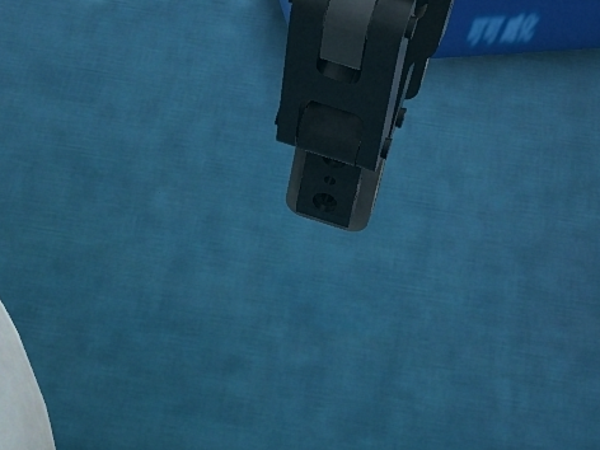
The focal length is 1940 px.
Camera-to-point (x=290, y=403) range? Answer in a sentence.
By my estimate, point (x=290, y=403) is 0.688 metres from the camera.
Depth check: which is nearer the camera, point (x=204, y=404) or point (x=184, y=47)? Answer in a sentence.
Of point (x=204, y=404) and point (x=184, y=47), the shallower in depth is point (x=204, y=404).
Let me know the depth of point (x=73, y=160). Answer in a sentence.
The camera sees point (x=73, y=160) at a depth of 0.766 metres.
what is distance of point (x=87, y=323) to the camera
Answer in a sentence.
The depth of point (x=87, y=323) is 0.706 metres.
So how far away from us is point (x=61, y=125) in this picture? Answer in a sentence.
The distance from the camera to point (x=61, y=125) is 0.781 metres.
